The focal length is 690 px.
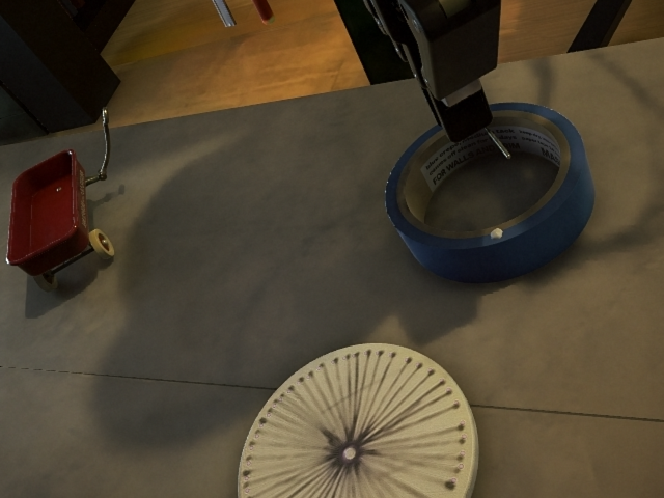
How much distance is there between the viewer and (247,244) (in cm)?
40.3

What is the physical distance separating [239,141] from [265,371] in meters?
0.197

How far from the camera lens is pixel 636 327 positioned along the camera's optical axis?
27.2 cm

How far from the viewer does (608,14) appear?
4.677 ft

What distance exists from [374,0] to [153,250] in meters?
0.240

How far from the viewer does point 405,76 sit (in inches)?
35.49

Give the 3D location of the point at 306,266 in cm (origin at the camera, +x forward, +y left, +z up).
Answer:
(37.1, 1.4, -0.9)

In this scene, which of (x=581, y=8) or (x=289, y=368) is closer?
(x=289, y=368)

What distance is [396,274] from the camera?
34.1cm

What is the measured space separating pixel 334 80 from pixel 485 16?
1721mm

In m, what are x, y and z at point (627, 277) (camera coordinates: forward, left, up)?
(0.287, -0.123, -0.012)

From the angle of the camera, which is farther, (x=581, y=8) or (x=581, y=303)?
(x=581, y=8)

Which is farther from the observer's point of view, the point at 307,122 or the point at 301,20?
the point at 301,20

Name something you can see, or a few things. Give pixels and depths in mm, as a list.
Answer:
- red toy cart (60, 184): 490 mm

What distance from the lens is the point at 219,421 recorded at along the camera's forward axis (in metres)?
0.329

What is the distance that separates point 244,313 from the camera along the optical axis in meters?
0.368

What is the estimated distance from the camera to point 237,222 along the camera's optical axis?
16.54 inches

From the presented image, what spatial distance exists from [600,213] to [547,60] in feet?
0.404
